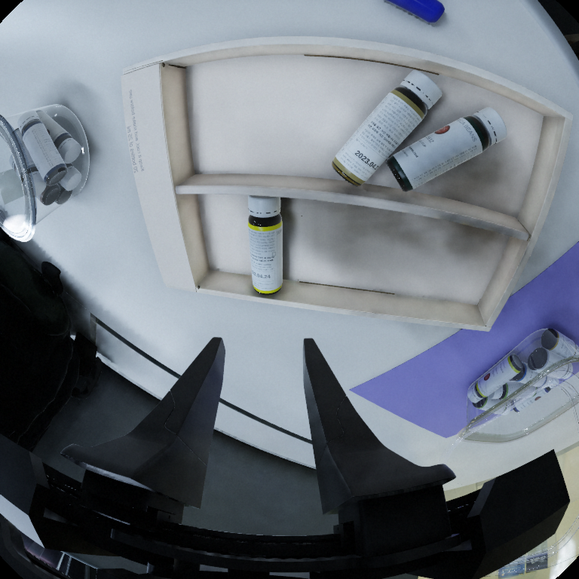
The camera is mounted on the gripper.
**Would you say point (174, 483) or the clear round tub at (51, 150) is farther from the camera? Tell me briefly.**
the clear round tub at (51, 150)

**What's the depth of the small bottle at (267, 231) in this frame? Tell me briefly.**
About 17.3 cm.

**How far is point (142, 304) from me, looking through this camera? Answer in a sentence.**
Its depth is about 29.5 cm.

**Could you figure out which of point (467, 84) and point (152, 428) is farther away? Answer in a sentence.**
Point (467, 84) is the more distant one.

